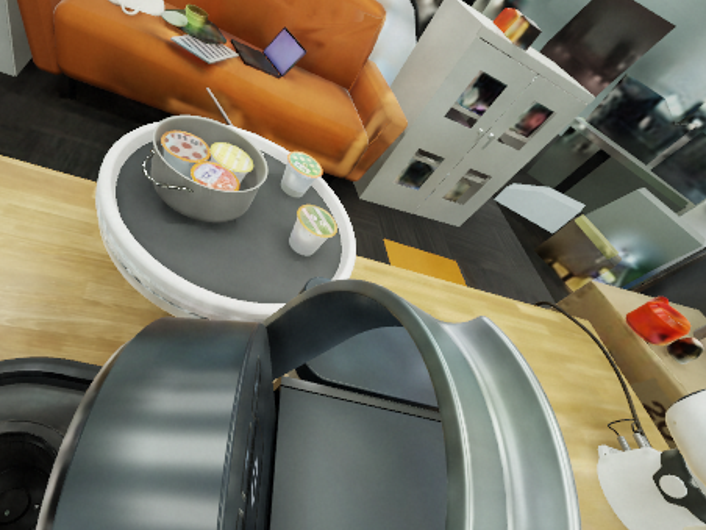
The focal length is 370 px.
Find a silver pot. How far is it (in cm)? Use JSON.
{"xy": [175, 188], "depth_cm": 34.8}
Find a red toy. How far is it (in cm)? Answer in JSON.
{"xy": [650, 318], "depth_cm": 101.0}
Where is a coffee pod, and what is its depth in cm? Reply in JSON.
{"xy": [299, 183], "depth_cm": 47.7}
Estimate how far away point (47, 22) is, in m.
1.435
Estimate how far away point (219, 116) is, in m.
1.771
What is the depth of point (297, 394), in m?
0.194
